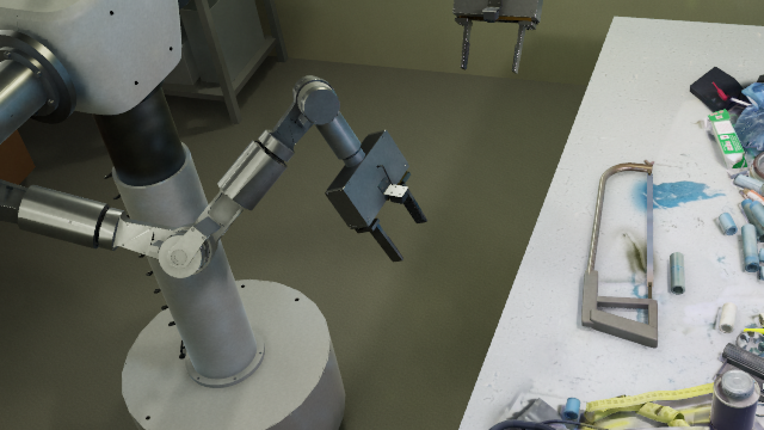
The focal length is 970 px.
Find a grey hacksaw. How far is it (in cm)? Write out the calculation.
Position in the image: (633, 331)
Opposite edges: (588, 253), (652, 253)
Apparent size = 652 − 588 = 64 px
True size ≈ 11.2 cm
Distance from the camera = focal length × true size / apparent size = 970 × 11.2 / 64 = 169.8 cm
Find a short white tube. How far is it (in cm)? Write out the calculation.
Position in the image: (728, 315)
Opposite edges: (725, 333), (731, 302)
Apparent size = √((731 − 725)² + (333 − 302)²) = 32 px
True size ≈ 5.3 cm
Distance from the camera = focal length × true size / apparent size = 970 × 5.3 / 32 = 160.7 cm
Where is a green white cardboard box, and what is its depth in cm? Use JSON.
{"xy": [726, 131], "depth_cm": 190.0}
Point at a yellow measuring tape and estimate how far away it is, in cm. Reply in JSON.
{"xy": [642, 399], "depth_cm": 148.3}
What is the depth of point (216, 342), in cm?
219.4
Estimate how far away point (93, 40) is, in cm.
159.6
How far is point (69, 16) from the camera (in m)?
1.550
